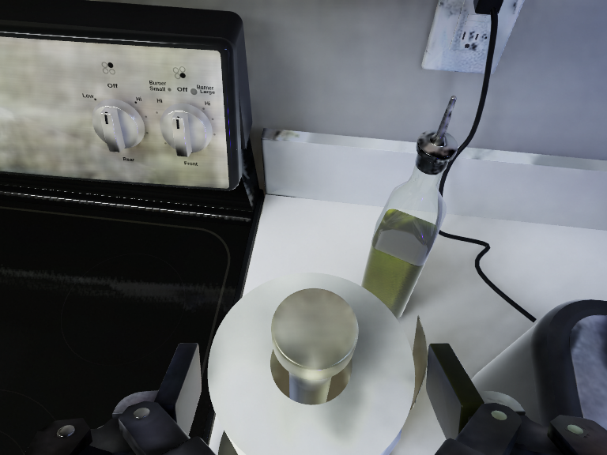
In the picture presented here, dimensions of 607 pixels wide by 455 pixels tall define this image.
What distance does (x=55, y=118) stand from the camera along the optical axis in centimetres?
46.7

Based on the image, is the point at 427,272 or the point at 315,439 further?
the point at 427,272

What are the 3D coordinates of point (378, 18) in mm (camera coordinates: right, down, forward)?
(76, -213, 469)

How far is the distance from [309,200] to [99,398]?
1.186 ft

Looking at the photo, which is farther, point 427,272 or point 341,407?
point 427,272

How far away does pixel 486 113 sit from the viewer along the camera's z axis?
0.55 m

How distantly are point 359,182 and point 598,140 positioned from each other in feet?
0.95

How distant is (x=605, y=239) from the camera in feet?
2.07

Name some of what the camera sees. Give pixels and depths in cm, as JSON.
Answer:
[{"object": "paper towel holder", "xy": [307, 352], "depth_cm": 18.1}, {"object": "olive oil bottle", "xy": [404, 246], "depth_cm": 43.7}]

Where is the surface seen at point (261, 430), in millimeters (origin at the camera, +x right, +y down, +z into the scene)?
(-19, 91, 206)

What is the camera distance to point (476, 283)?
0.59 metres

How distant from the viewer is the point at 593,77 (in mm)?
494

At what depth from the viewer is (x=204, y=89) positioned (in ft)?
1.44

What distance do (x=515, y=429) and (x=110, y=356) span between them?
497 mm

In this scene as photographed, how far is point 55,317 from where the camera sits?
0.55 metres

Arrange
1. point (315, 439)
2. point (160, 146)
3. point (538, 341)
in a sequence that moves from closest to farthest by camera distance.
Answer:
point (315, 439), point (538, 341), point (160, 146)

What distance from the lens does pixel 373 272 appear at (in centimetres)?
49.8

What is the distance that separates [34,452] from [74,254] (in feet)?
1.77
